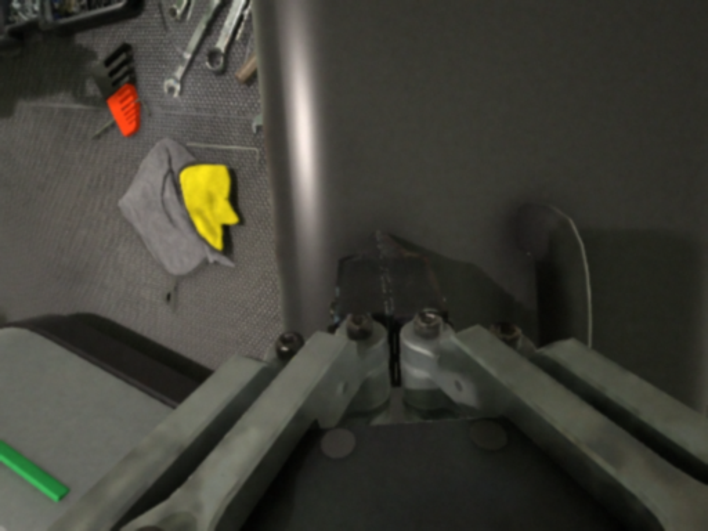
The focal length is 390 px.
The point at x=89, y=421 or the point at x=501, y=327, which one's closer?
(1) the point at x=89, y=421
(2) the point at x=501, y=327
Answer: (2) the point at x=501, y=327
The point at x=331, y=191 or the long combination wrench at x=234, y=15, which one's closer?
(1) the long combination wrench at x=234, y=15
(2) the point at x=331, y=191
Answer: (2) the point at x=331, y=191
The point at x=622, y=322 or the point at x=53, y=260, which one's closer?
(1) the point at x=53, y=260
(2) the point at x=622, y=322
Answer: (2) the point at x=622, y=322
